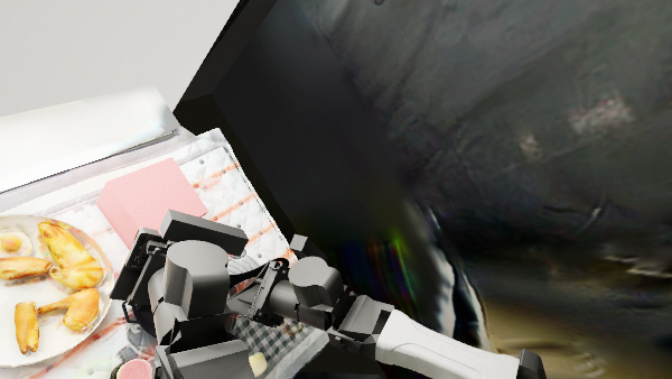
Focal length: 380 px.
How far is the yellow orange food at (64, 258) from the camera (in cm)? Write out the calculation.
Physical size: about 9.6 cm
Opposite edges: (41, 235), (93, 286)
Size in the image = sqrt((93 - 41)^2 + (286 - 235)^2) = 73 px
Distance from the camera = focal length * physical size / size in the image = 380 * 9.6 / 73 = 50.0 cm
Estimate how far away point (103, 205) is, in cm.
56.2
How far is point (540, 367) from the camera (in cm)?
49.1
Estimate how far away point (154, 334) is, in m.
0.567
